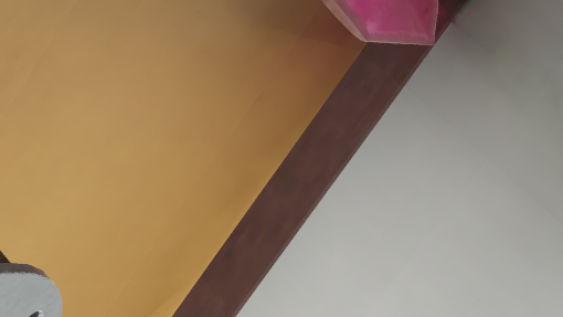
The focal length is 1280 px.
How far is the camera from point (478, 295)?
1.506 metres

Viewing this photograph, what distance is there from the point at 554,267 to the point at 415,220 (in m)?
0.183

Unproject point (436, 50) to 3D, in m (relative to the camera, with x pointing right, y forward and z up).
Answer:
(0.188, 1.549, 0.131)

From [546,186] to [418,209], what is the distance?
0.165 meters

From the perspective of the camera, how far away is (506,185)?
1.494 metres

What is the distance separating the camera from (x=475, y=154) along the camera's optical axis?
4.975 ft

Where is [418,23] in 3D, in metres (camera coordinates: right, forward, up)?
(0.136, 1.259, 0.133)

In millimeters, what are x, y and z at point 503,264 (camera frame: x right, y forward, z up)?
(259, 1491, -123)

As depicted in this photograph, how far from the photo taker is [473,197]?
1.515 meters

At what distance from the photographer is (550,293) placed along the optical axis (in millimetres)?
1461

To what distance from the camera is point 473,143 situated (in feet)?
4.982

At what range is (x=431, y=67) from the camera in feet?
5.091

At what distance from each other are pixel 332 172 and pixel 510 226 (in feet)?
0.788

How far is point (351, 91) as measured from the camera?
1.594m

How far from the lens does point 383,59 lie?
5.160ft
